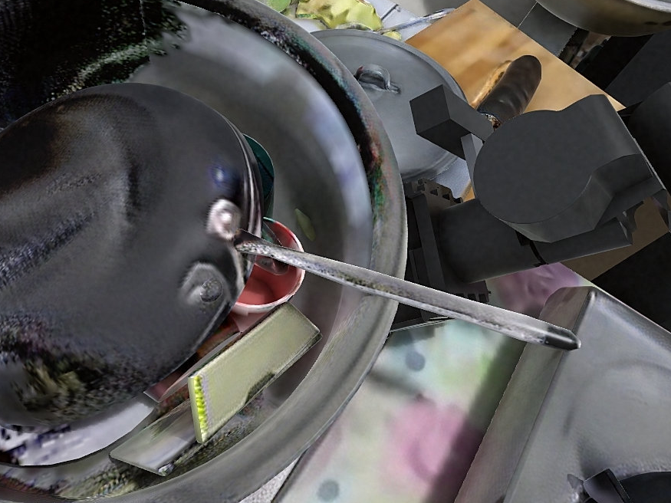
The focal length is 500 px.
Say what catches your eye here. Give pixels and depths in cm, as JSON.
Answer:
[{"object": "pale green slab", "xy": [231, 371], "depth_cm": 27.2}]

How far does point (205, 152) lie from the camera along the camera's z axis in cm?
30.8

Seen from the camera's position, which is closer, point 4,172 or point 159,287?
point 159,287

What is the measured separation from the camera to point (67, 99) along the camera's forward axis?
0.36 meters

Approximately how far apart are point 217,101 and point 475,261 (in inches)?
10.79

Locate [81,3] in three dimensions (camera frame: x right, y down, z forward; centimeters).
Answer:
(-19.3, -18.8, 37.3)

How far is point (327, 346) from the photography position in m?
0.31

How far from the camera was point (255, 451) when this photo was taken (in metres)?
0.24

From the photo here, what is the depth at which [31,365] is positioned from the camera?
26.3 centimetres

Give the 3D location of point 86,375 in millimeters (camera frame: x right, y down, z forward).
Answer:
(-136, 68, 266)

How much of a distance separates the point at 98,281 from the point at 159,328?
42 mm

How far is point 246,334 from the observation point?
286mm

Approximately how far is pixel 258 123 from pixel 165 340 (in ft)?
0.79

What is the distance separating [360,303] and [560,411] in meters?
0.15

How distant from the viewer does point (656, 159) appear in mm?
282

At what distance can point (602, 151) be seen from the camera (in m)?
0.23

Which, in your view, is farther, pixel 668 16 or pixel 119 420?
pixel 668 16

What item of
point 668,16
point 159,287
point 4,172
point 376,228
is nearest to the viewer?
point 159,287
